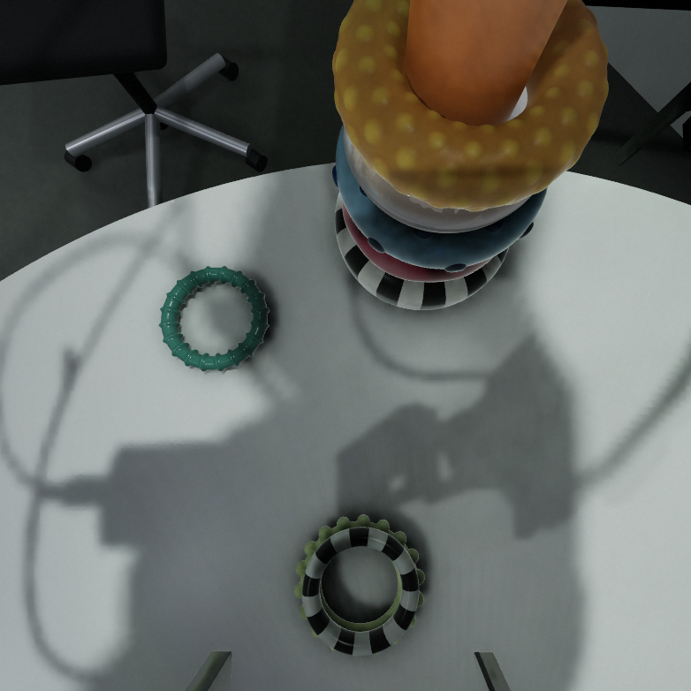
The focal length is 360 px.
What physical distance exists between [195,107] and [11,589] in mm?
1625

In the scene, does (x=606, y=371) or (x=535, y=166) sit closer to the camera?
(x=535, y=166)

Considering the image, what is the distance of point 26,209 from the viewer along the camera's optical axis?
4.649 ft

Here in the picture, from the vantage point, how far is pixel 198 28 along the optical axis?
1.48 metres

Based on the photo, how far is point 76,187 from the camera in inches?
55.73

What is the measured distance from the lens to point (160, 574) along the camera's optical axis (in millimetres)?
208

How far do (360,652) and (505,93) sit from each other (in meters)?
0.24

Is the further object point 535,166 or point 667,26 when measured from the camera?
point 667,26

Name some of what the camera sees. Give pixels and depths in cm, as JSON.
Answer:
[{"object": "yellow ring", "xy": [547, 124], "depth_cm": 10.1}, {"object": "dark green ring", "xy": [173, 305], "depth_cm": 22.1}, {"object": "striped ring", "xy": [378, 637], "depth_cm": 17.7}]

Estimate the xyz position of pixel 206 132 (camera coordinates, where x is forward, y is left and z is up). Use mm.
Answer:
(1272, 449, 705)

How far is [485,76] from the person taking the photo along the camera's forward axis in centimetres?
9.4

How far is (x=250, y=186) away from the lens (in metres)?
0.24

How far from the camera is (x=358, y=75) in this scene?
0.11 m

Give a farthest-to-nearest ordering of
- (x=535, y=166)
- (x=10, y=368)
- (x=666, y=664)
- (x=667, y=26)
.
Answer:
(x=667, y=26), (x=10, y=368), (x=666, y=664), (x=535, y=166)

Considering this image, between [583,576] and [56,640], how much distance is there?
0.29 meters

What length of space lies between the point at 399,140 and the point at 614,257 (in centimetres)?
18.8

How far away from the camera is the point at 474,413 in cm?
20.6

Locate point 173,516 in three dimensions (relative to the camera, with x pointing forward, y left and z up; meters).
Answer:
(0.213, 0.094, -0.096)
